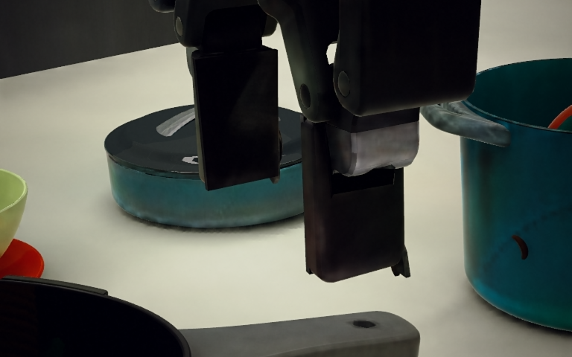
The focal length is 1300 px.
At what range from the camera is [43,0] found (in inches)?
58.41

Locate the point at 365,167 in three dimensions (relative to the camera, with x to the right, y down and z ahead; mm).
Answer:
(17, -2, 278)

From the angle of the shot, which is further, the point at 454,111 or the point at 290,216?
the point at 290,216

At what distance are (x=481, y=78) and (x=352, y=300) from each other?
107 millimetres

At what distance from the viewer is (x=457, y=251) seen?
574mm

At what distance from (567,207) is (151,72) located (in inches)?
18.51

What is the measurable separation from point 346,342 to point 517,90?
24.7 centimetres

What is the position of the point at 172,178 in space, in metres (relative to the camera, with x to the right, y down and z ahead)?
(-0.052, 0.000, 0.599)

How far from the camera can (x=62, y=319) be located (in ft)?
1.154

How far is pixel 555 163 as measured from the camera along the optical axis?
1.530 ft

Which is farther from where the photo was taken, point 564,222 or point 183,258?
point 183,258

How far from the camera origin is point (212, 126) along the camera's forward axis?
0.350m

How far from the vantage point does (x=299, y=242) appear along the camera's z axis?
588 millimetres

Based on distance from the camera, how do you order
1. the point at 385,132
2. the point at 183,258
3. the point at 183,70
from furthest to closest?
the point at 183,70, the point at 183,258, the point at 385,132

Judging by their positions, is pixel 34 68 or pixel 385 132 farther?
pixel 34 68

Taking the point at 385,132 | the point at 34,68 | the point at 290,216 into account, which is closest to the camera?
the point at 385,132

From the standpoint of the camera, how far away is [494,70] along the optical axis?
1.798ft

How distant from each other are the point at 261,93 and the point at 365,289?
0.200m

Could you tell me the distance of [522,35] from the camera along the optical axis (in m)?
0.966

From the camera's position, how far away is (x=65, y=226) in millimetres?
615

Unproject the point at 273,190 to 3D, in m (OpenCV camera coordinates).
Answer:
(-0.006, 0.005, 0.603)

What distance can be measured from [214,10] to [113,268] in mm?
242

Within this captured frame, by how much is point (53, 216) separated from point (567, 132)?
273mm
